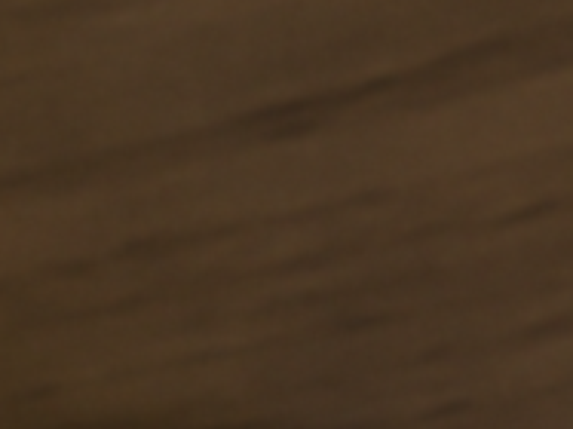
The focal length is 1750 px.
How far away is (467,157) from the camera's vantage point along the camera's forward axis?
0.134 m

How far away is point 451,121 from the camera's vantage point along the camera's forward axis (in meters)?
0.132

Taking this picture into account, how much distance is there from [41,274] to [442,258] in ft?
0.103

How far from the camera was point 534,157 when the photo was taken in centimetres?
13.5

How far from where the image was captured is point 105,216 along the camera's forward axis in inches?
5.27

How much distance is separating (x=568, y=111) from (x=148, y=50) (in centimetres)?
3.2

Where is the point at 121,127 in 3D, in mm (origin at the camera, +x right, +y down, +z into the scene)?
(-12, -6, 130)

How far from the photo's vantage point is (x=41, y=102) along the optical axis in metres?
0.128

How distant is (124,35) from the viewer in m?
0.126

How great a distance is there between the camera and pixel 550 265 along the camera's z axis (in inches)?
5.50

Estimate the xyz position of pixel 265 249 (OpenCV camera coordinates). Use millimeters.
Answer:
(-2, 3, 137)

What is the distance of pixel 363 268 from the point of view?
13.8cm

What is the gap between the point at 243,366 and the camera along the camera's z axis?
142 millimetres

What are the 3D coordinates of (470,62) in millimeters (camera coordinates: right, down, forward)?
(13, -11, 130)
